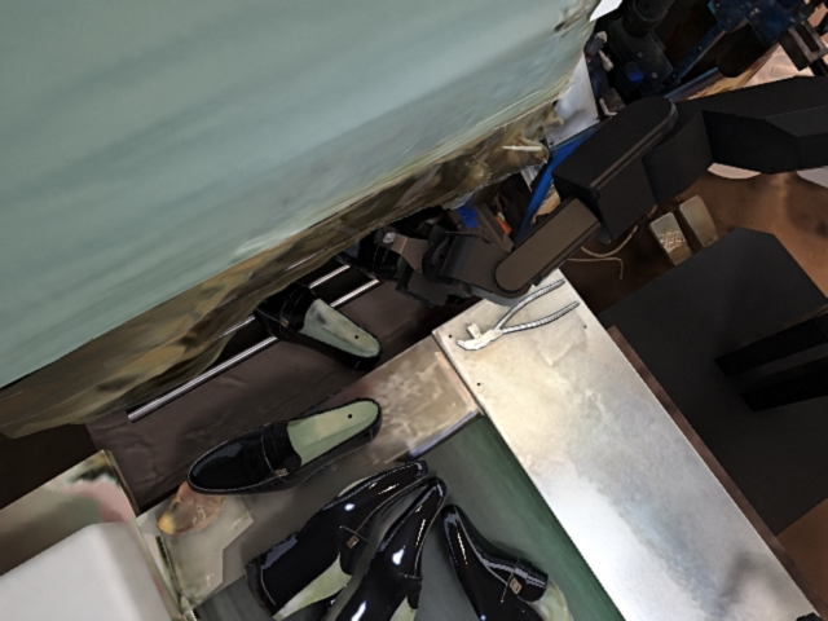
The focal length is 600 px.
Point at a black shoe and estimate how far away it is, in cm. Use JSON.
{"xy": [311, 436], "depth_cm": 76.9}
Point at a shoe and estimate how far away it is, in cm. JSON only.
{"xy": [342, 544], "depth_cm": 75.0}
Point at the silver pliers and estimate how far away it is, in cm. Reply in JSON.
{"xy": [481, 342], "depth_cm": 87.6}
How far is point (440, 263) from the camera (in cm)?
80.7
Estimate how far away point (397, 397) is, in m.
0.882
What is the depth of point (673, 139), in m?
0.738
